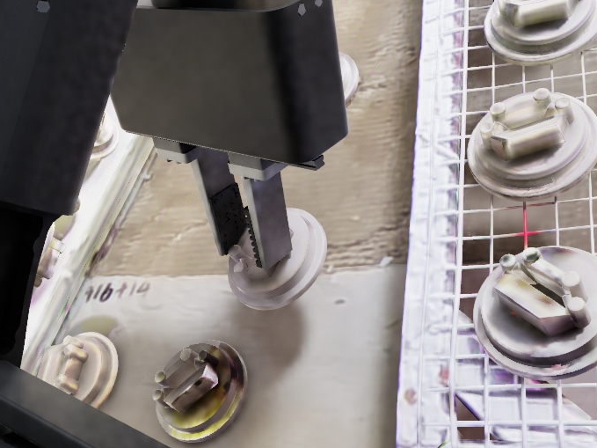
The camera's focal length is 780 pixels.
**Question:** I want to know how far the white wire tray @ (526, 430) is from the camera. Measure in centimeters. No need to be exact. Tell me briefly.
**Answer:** Its depth is about 34 cm.

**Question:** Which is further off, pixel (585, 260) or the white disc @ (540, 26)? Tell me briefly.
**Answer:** The white disc @ (540, 26) is more distant.

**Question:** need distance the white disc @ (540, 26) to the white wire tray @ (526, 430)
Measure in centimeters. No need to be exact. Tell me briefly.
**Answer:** roughly 23 cm

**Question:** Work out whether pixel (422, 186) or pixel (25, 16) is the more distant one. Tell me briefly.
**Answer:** Pixel (422, 186) is the more distant one.

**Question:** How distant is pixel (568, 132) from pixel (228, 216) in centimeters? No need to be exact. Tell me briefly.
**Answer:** Just about 19 cm.

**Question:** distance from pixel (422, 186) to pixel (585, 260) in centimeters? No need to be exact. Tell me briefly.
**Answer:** roughly 10 cm

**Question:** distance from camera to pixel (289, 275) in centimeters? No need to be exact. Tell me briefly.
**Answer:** The depth is 45 cm.

